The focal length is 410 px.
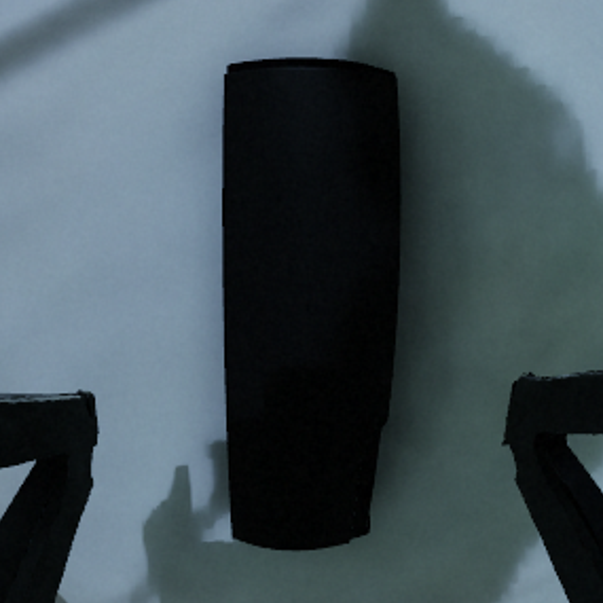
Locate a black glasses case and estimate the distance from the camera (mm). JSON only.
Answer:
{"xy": [343, 252], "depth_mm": 108}

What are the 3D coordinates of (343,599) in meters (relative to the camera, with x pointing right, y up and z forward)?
(0.025, -0.155, 0.173)

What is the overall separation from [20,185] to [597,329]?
24.7 cm

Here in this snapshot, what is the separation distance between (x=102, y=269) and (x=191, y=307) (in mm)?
38

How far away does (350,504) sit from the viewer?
130 mm

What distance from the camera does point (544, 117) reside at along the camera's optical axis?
0.405 feet

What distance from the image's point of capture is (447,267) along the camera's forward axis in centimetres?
13.7

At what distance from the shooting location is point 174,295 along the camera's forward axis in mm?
140

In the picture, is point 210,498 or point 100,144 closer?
point 100,144

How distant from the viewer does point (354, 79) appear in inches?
3.88

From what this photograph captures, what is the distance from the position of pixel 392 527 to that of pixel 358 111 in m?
0.17

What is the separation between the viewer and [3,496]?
6.96 inches

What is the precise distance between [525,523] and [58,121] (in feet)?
0.91

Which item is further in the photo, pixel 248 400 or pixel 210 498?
pixel 210 498

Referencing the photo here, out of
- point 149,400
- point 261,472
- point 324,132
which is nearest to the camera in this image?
point 324,132

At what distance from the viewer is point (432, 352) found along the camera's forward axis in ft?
0.47

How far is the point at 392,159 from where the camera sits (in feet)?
0.35

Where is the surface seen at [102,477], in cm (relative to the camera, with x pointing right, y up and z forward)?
(-8.9, -8.7, 16.6)
